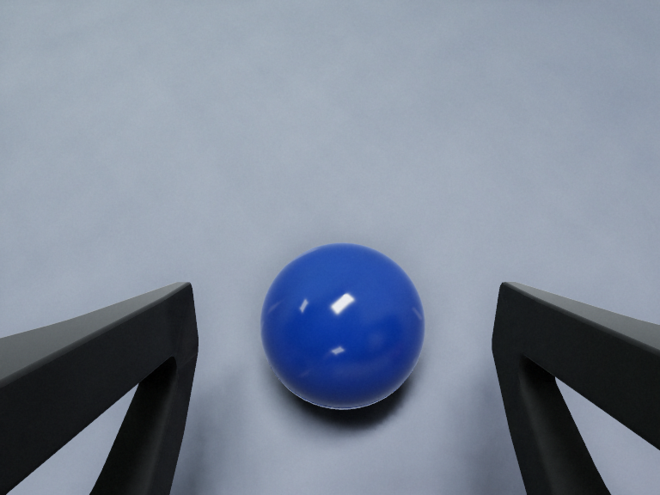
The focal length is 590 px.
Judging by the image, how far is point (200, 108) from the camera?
170 mm

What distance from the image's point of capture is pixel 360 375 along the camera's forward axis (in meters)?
0.108

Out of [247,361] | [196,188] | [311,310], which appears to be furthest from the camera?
[196,188]

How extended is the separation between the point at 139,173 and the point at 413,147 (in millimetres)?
76

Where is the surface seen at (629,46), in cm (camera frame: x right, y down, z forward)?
(9.2, -6.2, 18.0)

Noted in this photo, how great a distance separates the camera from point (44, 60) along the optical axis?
0.179 metres

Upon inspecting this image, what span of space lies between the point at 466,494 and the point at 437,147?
90 millimetres

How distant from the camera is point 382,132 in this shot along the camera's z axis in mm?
166

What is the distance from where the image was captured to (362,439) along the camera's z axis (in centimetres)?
12.9

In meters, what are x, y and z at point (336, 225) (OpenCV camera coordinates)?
(0.002, -0.006, 0.153)

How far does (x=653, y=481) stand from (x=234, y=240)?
111 millimetres

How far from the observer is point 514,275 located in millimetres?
146

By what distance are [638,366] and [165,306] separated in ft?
0.203

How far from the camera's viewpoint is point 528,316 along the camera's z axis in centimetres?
8.9

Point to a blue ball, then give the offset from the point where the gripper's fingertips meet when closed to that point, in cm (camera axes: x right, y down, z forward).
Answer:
[357, 299], offset (0.2, -0.2, 0.1)

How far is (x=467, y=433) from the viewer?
13.0 cm

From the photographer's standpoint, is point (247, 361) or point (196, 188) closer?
point (247, 361)

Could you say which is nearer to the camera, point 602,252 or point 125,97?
point 602,252
